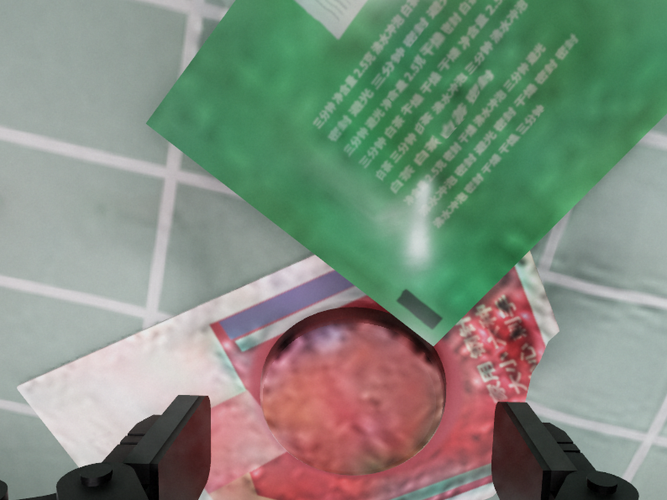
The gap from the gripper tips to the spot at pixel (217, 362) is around four centimetres.
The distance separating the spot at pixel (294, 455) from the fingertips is three centimetres.
